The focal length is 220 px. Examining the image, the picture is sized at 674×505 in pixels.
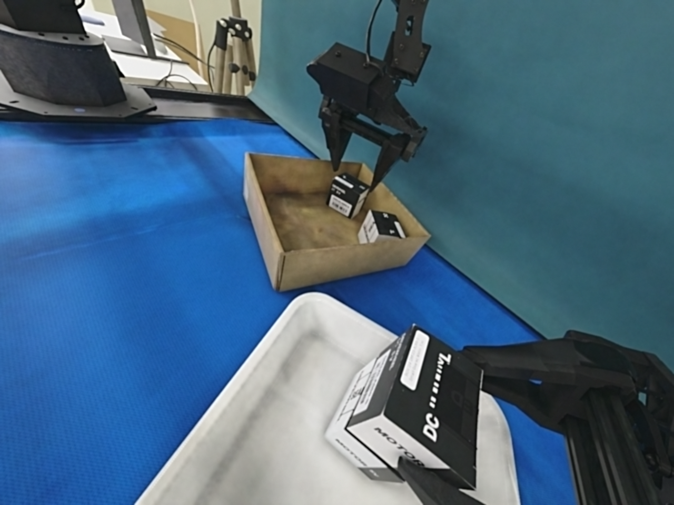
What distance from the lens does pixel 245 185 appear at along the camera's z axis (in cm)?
34.4

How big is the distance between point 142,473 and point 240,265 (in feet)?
0.607

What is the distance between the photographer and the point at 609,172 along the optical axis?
0.832ft

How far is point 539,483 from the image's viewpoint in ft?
0.680

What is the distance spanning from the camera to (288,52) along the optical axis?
0.533 meters

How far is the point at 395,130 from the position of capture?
41.0 centimetres

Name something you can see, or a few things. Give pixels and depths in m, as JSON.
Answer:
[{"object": "box", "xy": [340, 197], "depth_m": 0.394}]

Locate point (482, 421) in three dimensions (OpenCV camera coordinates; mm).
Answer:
(134, 155, 202)

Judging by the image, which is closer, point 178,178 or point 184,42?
point 178,178

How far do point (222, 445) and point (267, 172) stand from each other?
0.340 meters

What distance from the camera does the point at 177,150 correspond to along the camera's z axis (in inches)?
15.96

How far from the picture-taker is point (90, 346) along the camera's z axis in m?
0.182

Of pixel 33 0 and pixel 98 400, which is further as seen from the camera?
pixel 33 0

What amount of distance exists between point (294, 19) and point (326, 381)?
70.5cm

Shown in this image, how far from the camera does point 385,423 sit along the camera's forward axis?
105 millimetres

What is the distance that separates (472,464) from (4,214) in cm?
46.0

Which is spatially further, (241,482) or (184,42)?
(184,42)

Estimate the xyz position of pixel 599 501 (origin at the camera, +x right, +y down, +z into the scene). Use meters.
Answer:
(0.123, 0.117, 0.103)
